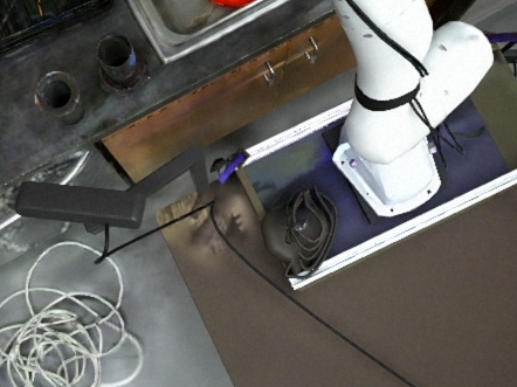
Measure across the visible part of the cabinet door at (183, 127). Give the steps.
Real size: about 45.0 cm
Edge pixels: (119, 162), (280, 75)
Size in pixels = sqrt((280 - 119)^2 + (162 - 75)^2) = 183 px
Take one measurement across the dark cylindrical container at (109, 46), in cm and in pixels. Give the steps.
Real size: about 9.7 cm
Edge pixels: (97, 66), (147, 63)
Size in pixels = sqrt((147 - 97)^2 + (66 - 63)^2) = 50 px
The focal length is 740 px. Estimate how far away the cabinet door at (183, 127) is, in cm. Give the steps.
Depth = focal length * real size / size in pixels = 740 * 45.0 / 183 = 182.0 cm
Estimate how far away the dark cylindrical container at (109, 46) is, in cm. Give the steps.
Depth = focal length * real size / size in pixels = 740 * 9.7 / 50 = 143.6 cm
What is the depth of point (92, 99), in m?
1.435
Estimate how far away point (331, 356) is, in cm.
147.9
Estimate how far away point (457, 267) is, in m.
1.477
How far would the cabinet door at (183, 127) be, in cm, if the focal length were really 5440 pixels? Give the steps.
Depth = focal length * real size / size in pixels = 5440 * 45.0 / 183 = 1337.7 cm
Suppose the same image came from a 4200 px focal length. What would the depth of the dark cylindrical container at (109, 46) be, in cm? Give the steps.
Depth = focal length * real size / size in pixels = 4200 * 9.7 / 50 = 814.8 cm
